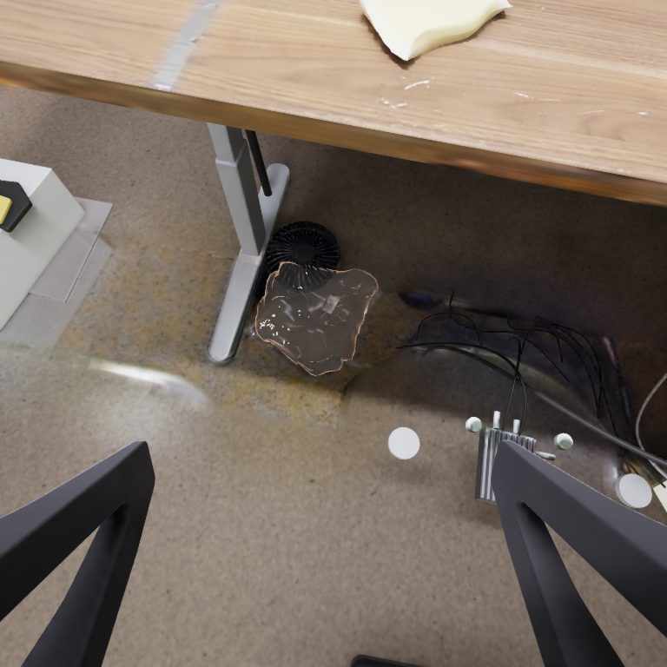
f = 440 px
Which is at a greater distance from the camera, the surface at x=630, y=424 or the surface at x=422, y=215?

The surface at x=422, y=215

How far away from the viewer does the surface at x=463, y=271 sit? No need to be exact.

~1.3 meters

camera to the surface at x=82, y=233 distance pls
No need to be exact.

~1.3 meters

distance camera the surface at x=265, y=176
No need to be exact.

~1.3 meters

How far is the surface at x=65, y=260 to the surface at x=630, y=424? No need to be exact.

~1.6 meters

